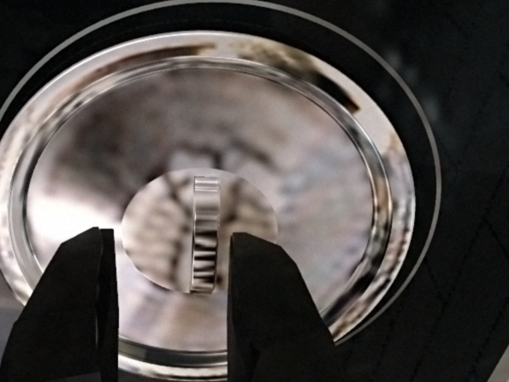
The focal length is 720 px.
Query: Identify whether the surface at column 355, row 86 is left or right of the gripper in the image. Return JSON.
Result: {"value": "right"}
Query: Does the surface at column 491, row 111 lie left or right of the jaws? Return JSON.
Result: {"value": "right"}
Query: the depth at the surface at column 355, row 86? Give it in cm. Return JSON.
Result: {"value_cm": 15}
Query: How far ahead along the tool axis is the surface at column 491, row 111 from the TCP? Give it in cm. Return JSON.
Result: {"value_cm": 2}
